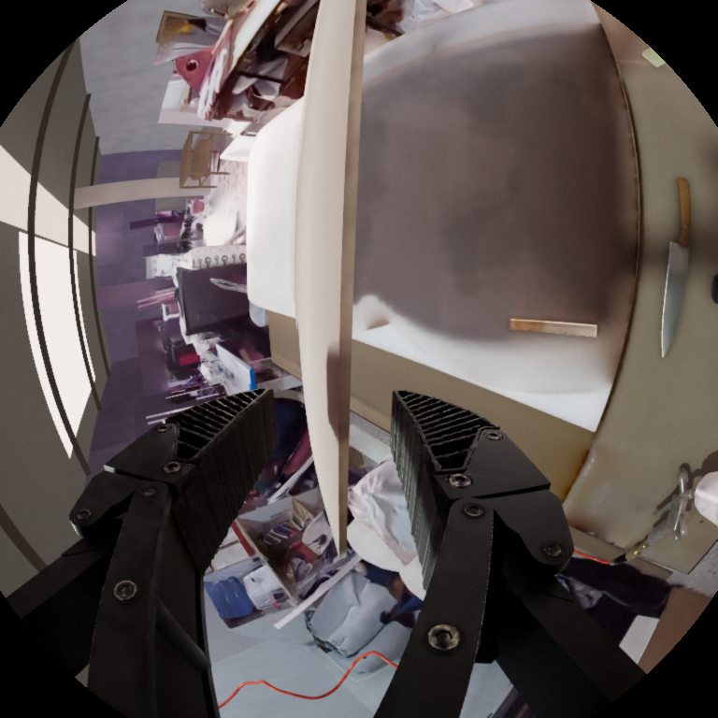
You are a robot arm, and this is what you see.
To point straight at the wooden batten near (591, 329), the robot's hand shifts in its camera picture up.
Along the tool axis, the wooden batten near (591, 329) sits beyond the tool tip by 247 mm.
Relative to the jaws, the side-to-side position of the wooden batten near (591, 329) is 374 mm right.
